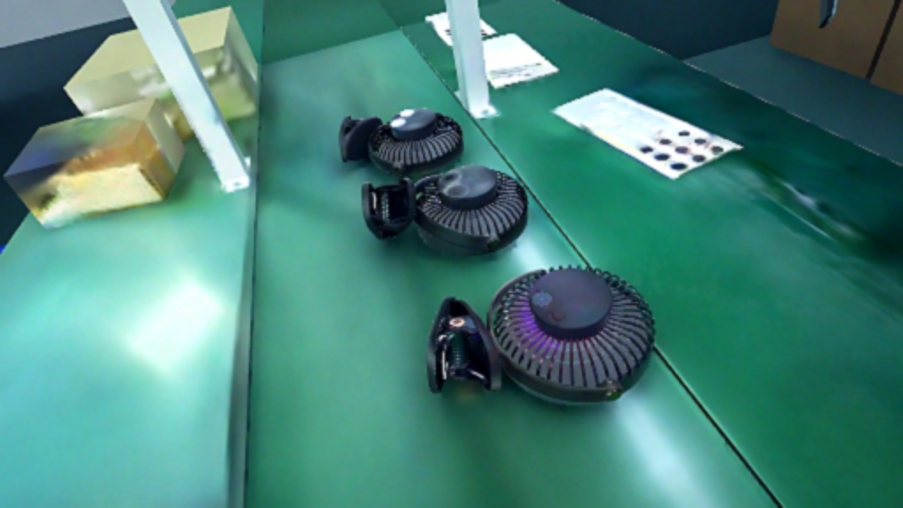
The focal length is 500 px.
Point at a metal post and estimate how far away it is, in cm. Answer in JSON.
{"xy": [159, 44], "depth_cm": 70.9}
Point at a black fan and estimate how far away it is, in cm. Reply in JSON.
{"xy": [484, 207], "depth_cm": 60.8}
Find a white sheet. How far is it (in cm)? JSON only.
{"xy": [611, 119], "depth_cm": 80.2}
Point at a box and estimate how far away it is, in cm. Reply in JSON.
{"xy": [50, 171], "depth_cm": 78.1}
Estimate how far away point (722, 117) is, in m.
0.756
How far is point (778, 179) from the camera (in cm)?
62.4
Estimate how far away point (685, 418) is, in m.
0.417
